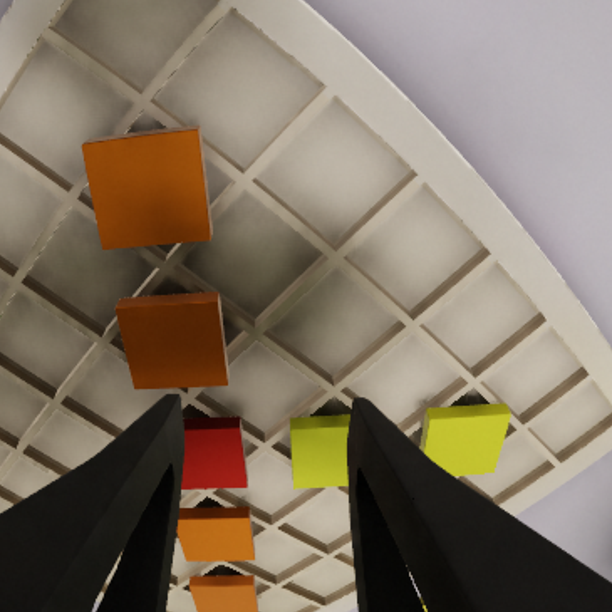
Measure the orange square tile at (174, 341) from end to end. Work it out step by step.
Real size ≈ 2.6 cm
Edge pixels: (124, 345), (224, 338)
Size in pixels = √((224 - 124)² + (345 - 338)²) = 100 px
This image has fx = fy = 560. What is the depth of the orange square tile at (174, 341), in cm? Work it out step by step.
Distance = focal length × real size / size in pixels = 560 × 2.6 / 100 = 14.6 cm
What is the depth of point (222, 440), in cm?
15.9
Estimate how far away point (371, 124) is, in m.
0.112
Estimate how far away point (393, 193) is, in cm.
12.4
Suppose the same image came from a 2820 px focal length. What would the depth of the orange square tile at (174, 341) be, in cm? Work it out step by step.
Distance = focal length × real size / size in pixels = 2820 × 2.6 / 100 = 73.3 cm
